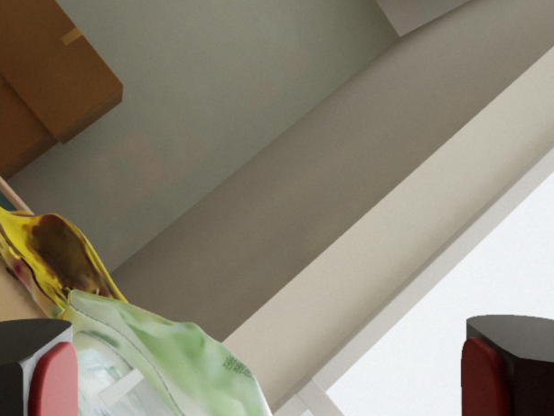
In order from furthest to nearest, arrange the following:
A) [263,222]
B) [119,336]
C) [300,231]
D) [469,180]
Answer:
[263,222], [300,231], [469,180], [119,336]

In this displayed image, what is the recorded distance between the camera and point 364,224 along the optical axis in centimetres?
119.0

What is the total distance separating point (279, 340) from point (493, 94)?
785 millimetres

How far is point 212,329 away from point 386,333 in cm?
38.7

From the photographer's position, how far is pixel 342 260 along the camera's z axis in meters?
1.177

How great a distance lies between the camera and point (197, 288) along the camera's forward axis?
158.3 centimetres

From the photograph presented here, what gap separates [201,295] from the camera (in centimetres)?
150.1

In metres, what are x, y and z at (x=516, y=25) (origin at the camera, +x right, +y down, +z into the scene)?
(0.781, -0.594, 1.750)

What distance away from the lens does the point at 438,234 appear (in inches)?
49.07

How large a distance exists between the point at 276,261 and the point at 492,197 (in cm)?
54.2

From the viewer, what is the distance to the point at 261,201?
204.9 cm

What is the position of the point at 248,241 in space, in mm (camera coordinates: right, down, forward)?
(-90, 103, 1670)

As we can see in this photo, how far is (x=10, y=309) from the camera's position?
1.508ft

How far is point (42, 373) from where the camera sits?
0.362ft

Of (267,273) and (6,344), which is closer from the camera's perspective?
(6,344)

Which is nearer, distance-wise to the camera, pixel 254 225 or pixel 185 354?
pixel 185 354

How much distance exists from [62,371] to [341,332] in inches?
43.43

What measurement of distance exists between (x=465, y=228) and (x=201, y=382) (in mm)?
831

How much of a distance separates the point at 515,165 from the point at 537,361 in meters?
1.317

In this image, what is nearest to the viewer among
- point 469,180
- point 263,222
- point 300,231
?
point 469,180

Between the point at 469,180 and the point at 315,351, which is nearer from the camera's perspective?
the point at 315,351

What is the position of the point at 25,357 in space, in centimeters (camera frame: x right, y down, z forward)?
(-5.1, 3.0, 10.8)

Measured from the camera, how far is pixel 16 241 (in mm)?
565
